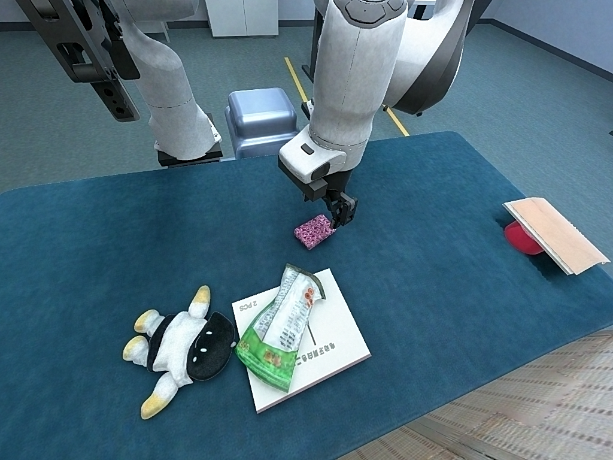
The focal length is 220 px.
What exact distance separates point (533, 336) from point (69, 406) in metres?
0.85

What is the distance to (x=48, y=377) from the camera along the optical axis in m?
0.35

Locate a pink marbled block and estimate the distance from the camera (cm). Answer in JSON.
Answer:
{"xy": [310, 231], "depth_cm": 52.3}

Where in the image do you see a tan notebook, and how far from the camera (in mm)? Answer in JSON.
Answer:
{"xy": [542, 213], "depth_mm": 566}

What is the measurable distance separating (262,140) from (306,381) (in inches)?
28.96

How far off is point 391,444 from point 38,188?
3.622 ft

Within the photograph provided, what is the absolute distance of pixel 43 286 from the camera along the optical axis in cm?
42.3

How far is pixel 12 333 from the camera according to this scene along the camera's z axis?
1.239 ft

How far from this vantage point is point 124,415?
1.097 feet

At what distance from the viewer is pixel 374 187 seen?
0.64 metres

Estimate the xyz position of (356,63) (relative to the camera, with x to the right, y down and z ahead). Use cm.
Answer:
(4.8, -16.0, 20.7)

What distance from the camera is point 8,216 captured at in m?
0.49

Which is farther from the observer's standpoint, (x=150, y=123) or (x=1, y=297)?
(x=150, y=123)

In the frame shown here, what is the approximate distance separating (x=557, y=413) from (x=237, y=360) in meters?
0.58

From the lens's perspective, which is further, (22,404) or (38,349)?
(38,349)

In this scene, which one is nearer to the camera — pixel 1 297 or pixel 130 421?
pixel 130 421

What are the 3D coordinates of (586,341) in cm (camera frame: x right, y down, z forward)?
(69.1, 27.3, 53.1)

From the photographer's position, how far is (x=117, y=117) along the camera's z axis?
0.21 m

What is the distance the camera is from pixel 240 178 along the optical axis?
61.6 cm
